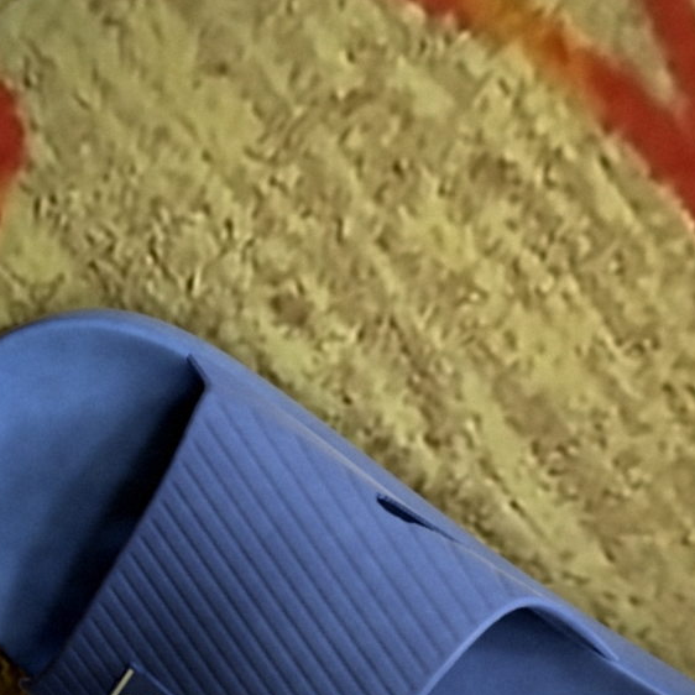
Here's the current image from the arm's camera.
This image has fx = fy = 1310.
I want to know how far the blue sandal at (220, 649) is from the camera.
31.4 cm.
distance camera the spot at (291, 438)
33.3 cm.
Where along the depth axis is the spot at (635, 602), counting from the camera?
38.5 cm.
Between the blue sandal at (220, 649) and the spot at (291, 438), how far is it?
5.5 cm.
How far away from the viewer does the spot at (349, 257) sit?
36.9 cm.
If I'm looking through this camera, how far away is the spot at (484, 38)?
35.9 cm.
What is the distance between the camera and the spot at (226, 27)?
35.8 cm.
